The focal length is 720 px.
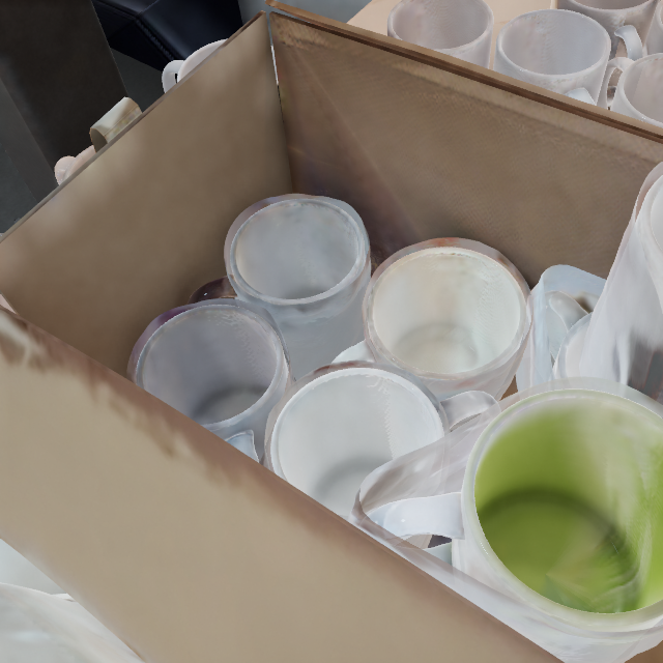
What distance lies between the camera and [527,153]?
1.197 ft

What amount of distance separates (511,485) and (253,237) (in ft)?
0.73

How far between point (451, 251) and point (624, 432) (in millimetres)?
194

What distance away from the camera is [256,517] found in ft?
0.81

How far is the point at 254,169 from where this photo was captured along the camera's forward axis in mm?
451

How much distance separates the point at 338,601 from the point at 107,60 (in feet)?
2.67

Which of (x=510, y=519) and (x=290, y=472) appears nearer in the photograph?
(x=510, y=519)

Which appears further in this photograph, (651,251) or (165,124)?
(165,124)

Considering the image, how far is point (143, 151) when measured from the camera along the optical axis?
14.11 inches

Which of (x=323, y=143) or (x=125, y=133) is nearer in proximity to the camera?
(x=125, y=133)

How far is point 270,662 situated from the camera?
248 mm

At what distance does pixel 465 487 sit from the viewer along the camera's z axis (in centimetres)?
24.1

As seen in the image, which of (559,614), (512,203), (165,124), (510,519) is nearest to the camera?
(559,614)

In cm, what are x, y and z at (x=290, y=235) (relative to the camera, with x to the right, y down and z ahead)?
(-2.7, -6.2, 47.2)

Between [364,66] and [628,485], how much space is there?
0.809ft

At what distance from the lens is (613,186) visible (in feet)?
1.14

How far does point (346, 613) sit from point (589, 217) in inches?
9.44

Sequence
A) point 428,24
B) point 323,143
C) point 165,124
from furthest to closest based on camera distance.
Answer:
point 428,24 > point 323,143 > point 165,124

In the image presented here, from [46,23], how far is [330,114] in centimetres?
52.0

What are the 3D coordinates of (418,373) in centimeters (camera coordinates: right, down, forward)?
(4.7, 2.3, 39.2)

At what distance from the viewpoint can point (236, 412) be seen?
18.63 inches

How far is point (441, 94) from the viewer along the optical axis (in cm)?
37.0

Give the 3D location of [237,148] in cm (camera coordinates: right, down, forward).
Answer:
(-5.5, -10.8, 42.7)
